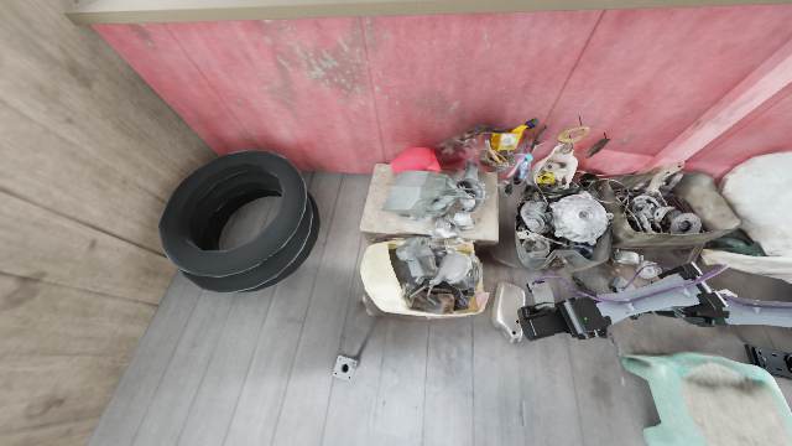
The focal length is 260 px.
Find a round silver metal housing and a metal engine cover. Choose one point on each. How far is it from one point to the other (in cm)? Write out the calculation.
Round silver metal housing: at (589, 213), depth ≈ 94.7 cm
Metal engine cover: at (507, 310), depth ≈ 93.3 cm
Difference in the image plane ≈ 46.1 cm
Depth difference = 94.7 - 93.3 = 1.4 cm
Straight-line distance = √(difference in the image plane² + depth difference²) = √(46.1² + 1.4²) = 46.1 cm
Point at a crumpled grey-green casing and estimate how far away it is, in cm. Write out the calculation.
Pixel: (438, 188)
Opposite edges: (434, 215), (442, 174)
Size in pixels = √((442 - 434)² + (215 - 174)²) = 42 px
Physical size ≈ 15.5 cm
Depth = focal length · physical size / size in pixels = 260 · 15.5 / 42 = 96.0 cm
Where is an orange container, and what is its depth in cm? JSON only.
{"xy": [507, 139], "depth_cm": 95.7}
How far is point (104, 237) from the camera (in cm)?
89.0
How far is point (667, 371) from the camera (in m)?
0.742
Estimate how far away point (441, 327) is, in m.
0.960
